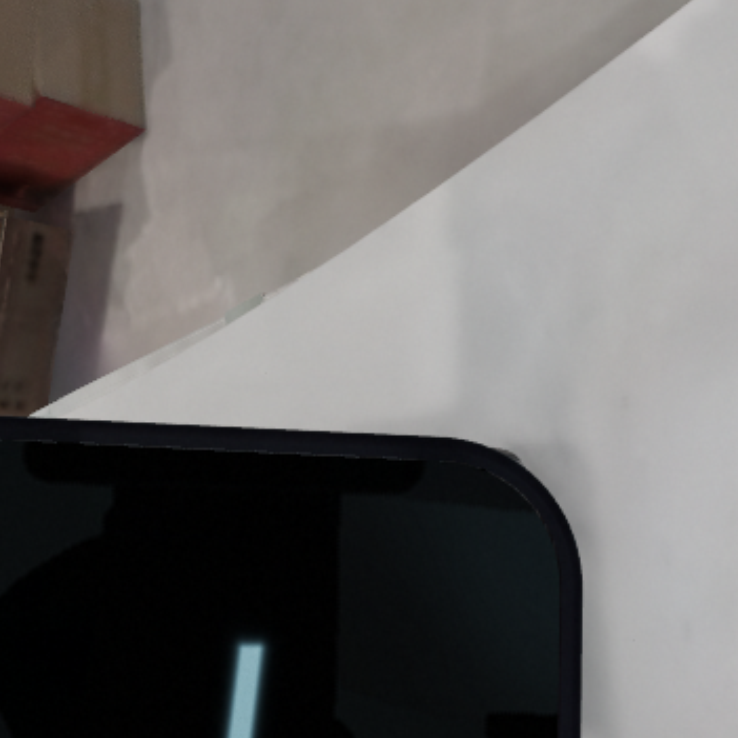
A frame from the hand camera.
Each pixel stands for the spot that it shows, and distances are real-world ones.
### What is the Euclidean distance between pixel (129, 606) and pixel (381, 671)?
2.5 centimeters

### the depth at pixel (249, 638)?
8.7 centimeters

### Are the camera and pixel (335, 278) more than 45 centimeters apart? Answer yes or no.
no

